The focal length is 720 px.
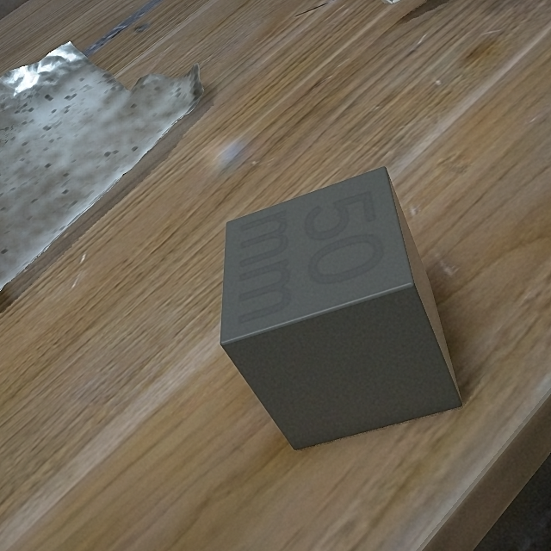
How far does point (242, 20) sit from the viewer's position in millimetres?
484

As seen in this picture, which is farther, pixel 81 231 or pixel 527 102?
pixel 81 231

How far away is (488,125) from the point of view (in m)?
0.29

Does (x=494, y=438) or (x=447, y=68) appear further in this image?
(x=447, y=68)

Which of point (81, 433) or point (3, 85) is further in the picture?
point (3, 85)

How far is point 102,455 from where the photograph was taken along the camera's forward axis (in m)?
0.25

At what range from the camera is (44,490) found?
0.814 feet

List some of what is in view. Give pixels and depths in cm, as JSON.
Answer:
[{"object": "dark grey cube", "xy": [313, 287], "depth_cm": 18.6}, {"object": "aluminum foil", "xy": [77, 116], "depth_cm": 47.6}]

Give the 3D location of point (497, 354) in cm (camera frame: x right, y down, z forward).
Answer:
(6.6, 2.3, 21.3)

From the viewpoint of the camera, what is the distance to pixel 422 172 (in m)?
0.29

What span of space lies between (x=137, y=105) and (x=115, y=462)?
10.37 inches

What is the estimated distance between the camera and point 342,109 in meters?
0.35

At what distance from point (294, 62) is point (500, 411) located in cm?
26.6

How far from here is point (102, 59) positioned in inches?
21.36

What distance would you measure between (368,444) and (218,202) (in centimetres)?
16.0

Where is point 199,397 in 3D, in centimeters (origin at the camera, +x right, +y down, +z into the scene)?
(-2.6, 4.2, 25.0)

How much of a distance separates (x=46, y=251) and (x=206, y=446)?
17.8 centimetres

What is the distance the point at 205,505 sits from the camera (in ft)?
0.71
